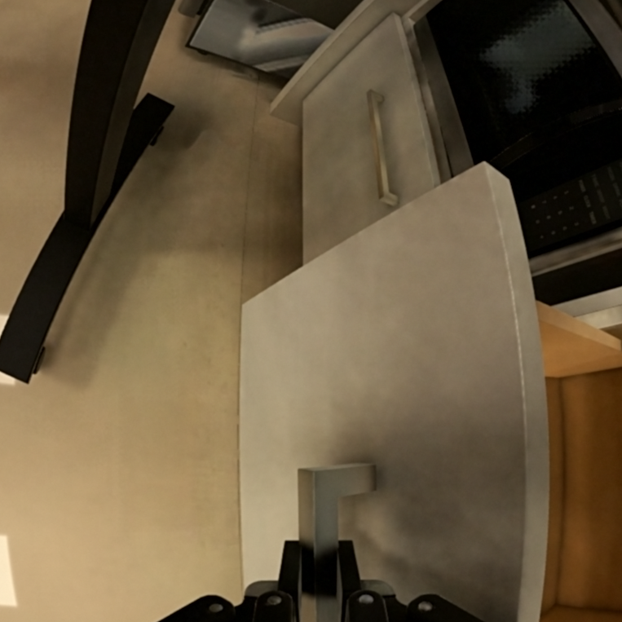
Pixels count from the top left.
What is the distance between the camera and the spot at (430, 56) (mm)?
Approximately 536 millimetres.
What is the distance between the camera and the spot at (405, 6) (mm)?
Approximately 632 millimetres.
What is the distance between the camera and the spot at (419, 172) (mm)?
Approximately 545 millimetres.
What is the distance between the camera and the spot at (402, 120) (mm)?
Approximately 590 millimetres.
What is the distance between the camera and the spot at (5, 330) (mm)?
Approximately 467 millimetres.
What is the distance between the camera and the spot at (412, 381) (mm)?
Approximately 149 millimetres.
Less than 70 millimetres between the lens and the spot at (443, 294)? Answer yes or no.
No.
